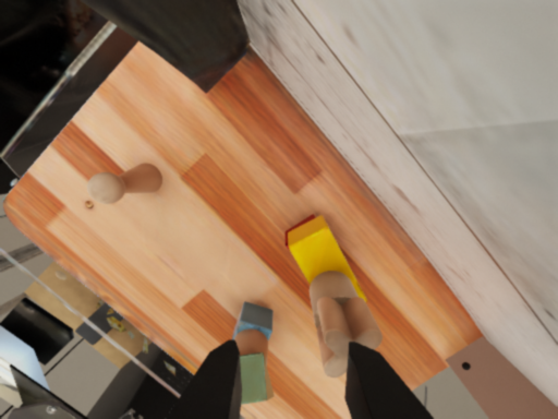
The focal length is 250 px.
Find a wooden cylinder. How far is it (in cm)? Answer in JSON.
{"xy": [327, 283], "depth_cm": 15.0}
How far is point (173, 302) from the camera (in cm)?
23.9
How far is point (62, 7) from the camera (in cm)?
27.6
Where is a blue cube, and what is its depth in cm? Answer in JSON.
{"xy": [264, 318], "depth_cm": 22.2}
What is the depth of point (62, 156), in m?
0.21
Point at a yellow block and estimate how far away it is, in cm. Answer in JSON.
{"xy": [318, 249], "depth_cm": 16.1}
